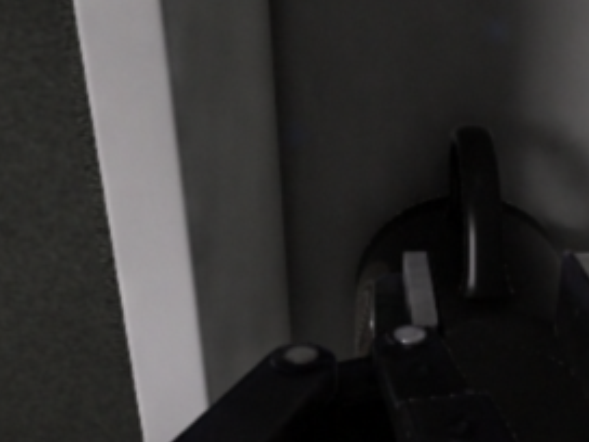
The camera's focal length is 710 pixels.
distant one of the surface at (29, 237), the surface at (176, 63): The surface at (29, 237).
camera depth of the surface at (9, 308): 120.8 centimetres.
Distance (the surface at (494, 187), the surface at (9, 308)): 112.1 centimetres.
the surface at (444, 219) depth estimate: 27.0 centimetres.
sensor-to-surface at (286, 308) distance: 31.5 centimetres.
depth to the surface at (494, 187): 22.0 centimetres.
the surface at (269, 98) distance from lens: 26.6 centimetres.
